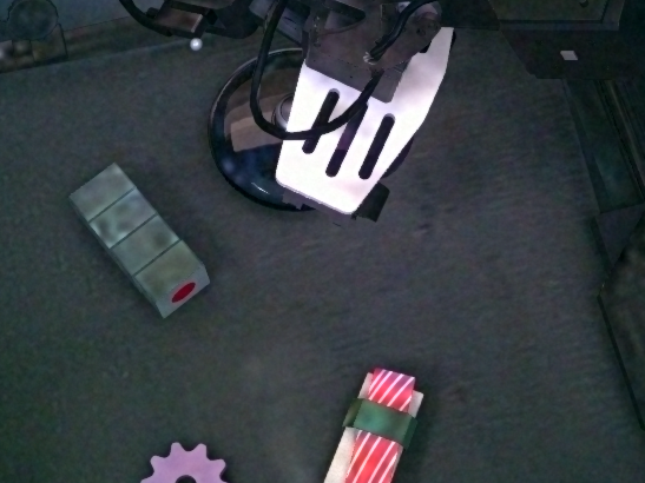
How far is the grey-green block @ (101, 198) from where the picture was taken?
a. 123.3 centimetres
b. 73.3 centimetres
b.
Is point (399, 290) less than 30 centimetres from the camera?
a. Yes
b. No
b.
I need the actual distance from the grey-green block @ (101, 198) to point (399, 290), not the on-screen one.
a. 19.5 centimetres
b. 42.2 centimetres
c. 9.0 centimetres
a.
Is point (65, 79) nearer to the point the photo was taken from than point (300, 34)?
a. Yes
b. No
b.
